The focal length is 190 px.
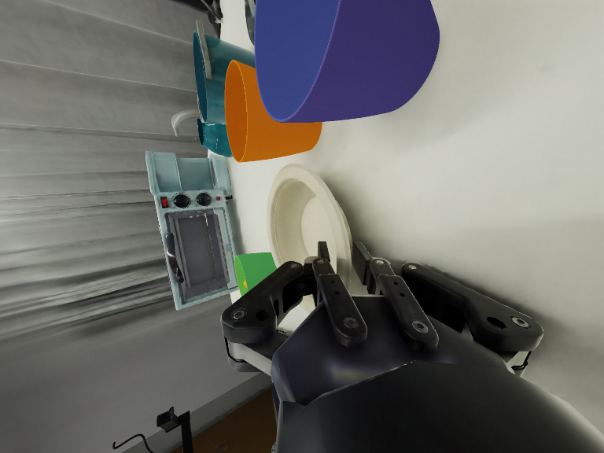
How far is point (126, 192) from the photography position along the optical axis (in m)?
1.34

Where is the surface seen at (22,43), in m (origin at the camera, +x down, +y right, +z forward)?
(-0.533, -0.815, 0.539)

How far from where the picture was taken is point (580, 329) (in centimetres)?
7.6

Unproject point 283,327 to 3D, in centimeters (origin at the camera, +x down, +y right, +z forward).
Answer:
(21.5, -3.9, 39.4)

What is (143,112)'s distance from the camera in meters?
0.85

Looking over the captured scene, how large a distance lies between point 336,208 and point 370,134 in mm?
64

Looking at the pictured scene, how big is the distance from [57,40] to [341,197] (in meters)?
1.00

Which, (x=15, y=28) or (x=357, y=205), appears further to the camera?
(x=15, y=28)

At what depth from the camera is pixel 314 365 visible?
0.06m

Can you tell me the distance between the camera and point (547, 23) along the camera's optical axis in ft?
0.23

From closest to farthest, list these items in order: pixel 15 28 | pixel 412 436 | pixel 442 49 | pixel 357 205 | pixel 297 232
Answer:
1. pixel 412 436
2. pixel 442 49
3. pixel 357 205
4. pixel 297 232
5. pixel 15 28

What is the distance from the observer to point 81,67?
0.63m

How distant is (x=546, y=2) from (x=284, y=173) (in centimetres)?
16.7

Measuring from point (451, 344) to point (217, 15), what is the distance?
25.60 inches

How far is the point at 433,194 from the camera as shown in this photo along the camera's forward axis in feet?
0.37

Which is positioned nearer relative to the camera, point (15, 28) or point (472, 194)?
point (472, 194)

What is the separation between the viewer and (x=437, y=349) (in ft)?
0.22

